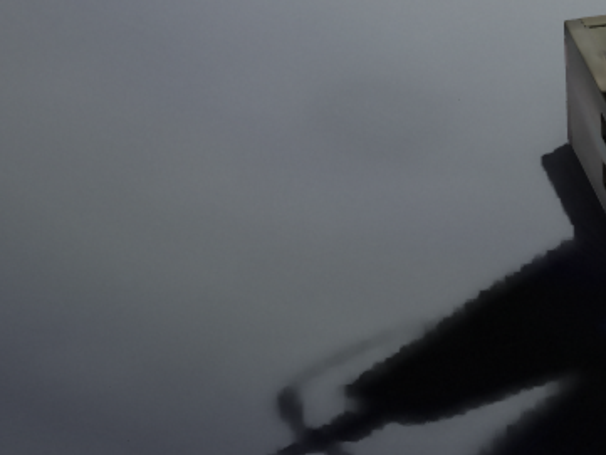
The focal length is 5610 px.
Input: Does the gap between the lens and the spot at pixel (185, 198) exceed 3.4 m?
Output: no
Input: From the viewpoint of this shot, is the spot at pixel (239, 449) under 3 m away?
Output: yes
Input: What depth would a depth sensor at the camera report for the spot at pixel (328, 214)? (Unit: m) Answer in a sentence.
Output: The picture puts the spot at pixel (328, 214) at a depth of 2.19 m.
